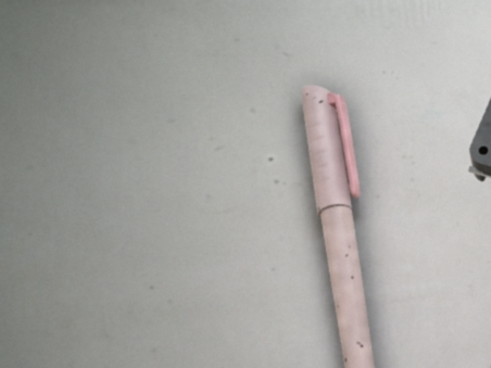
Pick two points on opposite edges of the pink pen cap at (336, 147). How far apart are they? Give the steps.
Physical size ≈ 1.7 cm
Endpoints: (309, 151), (353, 145)
Size in pixels = √((353 − 309)² + (151 − 145)²) = 44 px
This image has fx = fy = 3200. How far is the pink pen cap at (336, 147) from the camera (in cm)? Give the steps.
Depth = focal length × physical size ÷ size in pixels = 3200 × 1.7 ÷ 44 = 123.6 cm
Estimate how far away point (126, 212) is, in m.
1.27
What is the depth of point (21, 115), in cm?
128.9
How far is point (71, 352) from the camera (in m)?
1.25
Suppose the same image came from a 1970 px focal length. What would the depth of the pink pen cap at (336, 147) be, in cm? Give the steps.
Depth = focal length × physical size ÷ size in pixels = 1970 × 1.7 ÷ 44 = 76.1 cm
